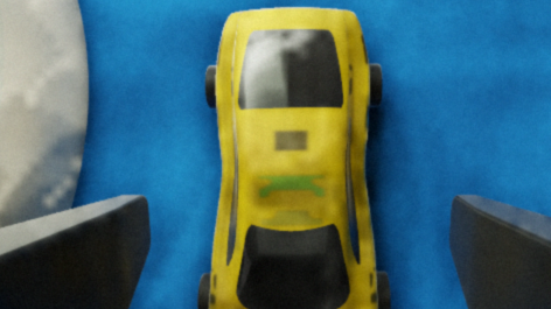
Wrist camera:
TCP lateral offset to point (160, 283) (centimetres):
left: 3
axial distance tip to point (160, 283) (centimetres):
1
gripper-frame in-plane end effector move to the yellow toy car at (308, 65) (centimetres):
right: 0 / up: 3
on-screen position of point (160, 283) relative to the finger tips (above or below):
below
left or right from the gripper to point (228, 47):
left
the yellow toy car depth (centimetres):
10
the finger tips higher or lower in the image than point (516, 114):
lower
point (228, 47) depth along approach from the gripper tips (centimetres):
2
